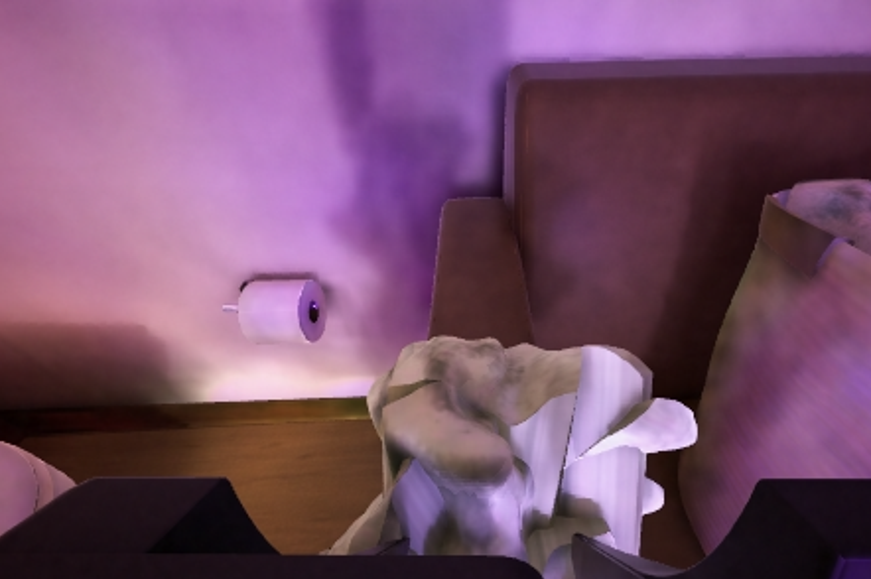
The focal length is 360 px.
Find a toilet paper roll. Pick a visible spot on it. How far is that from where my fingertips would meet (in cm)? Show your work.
Where the fingertips would meet: at (494, 542), depth ≈ 14.0 cm
Toilet paper roll: at (278, 323), depth ≈ 63.0 cm
Forward = object depth − fingertip depth = 63.0 − 14.0 = 49.0 cm
Right of the fingertips ≈ -36.5 cm
Down from the fingertips ≈ -7.2 cm
Straight-line distance = √(forward² + right² + down²) = √(49.0² + (-36.5)² + (-7.2)²) = 61.5 cm
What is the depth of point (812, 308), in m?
0.263
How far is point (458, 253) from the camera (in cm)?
42.8
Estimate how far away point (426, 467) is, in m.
0.139
